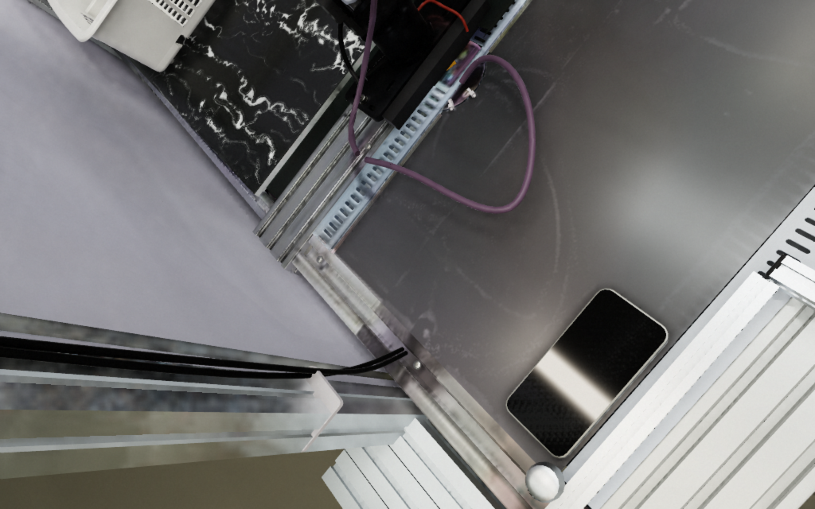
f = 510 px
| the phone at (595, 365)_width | 70mm |
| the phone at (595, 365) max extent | 145mm |
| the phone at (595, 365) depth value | 443mm |
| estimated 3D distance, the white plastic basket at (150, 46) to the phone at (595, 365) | 848mm |
